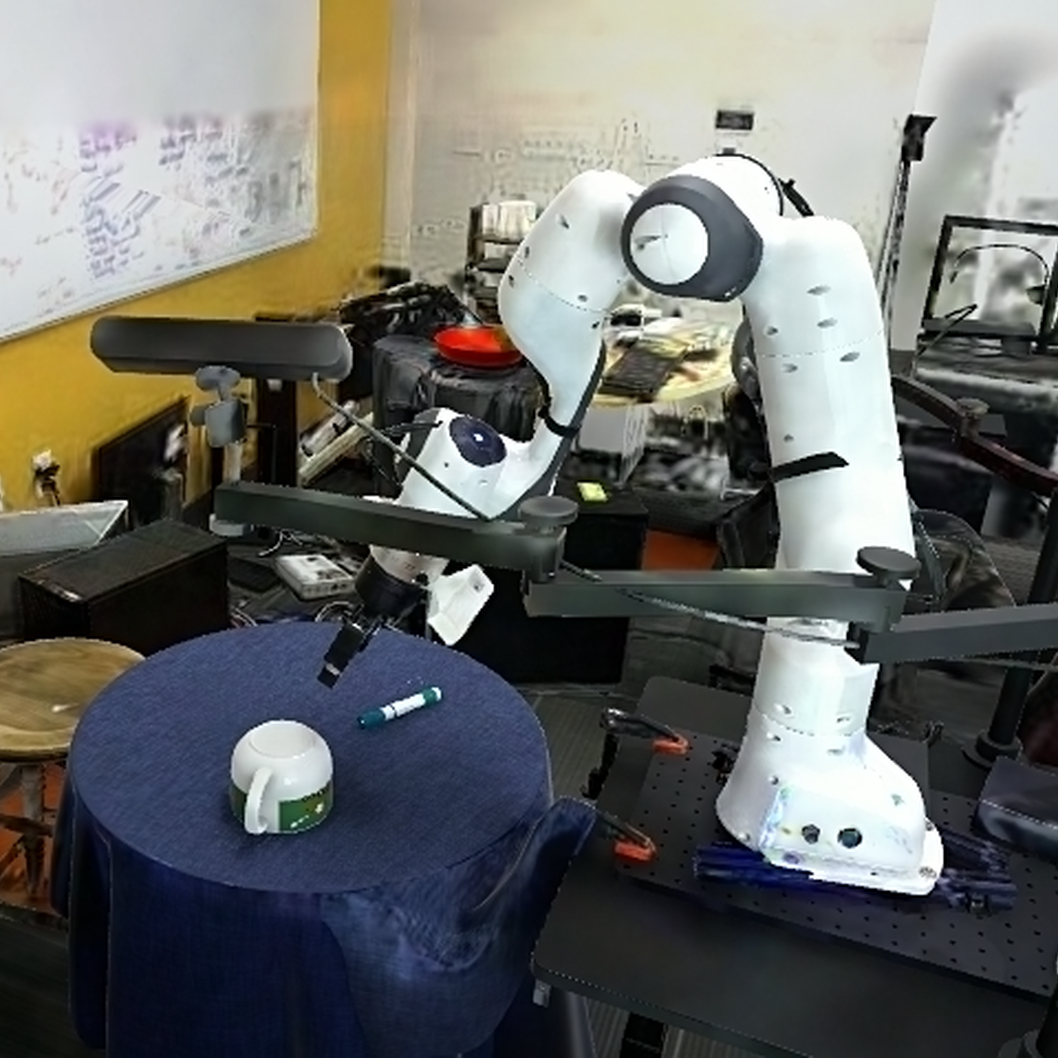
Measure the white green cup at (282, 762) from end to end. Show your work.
Real size: about 12.7 cm
Endpoints: (282, 721), (282, 832)
Size in pixels = 832 - 721 = 111 px
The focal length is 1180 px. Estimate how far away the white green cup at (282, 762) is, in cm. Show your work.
Depth = focal length * real size / size in pixels = 1180 * 12.7 / 111 = 135.0 cm
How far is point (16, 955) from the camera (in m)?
2.15
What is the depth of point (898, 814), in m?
1.16
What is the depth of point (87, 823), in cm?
136.9
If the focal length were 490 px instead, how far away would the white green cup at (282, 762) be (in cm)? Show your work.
Depth = focal length * real size / size in pixels = 490 * 12.7 / 111 = 56.1 cm
